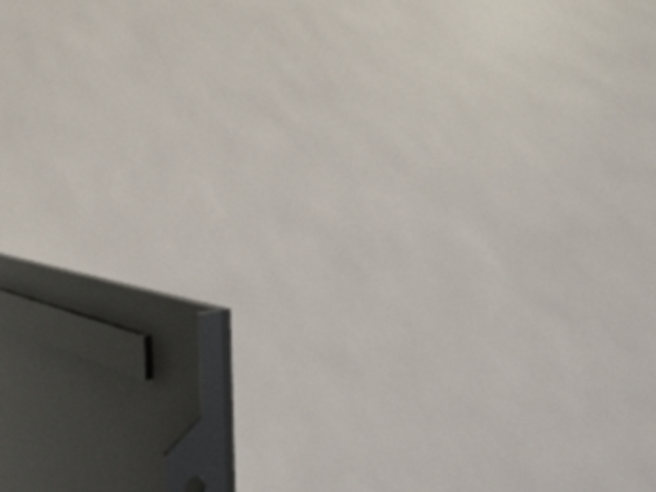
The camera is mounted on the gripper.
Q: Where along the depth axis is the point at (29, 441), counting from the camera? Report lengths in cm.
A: I'd estimate 22.2cm.
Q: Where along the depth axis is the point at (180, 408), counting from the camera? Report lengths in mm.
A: Looks like 170mm.
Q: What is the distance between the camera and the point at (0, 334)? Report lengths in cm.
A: About 22.8cm from the camera.
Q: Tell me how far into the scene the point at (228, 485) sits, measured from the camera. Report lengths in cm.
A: Somewhere near 16.2cm.
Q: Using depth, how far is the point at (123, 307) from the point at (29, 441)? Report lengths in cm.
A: It's about 6.2cm.
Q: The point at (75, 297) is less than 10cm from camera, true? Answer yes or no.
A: No
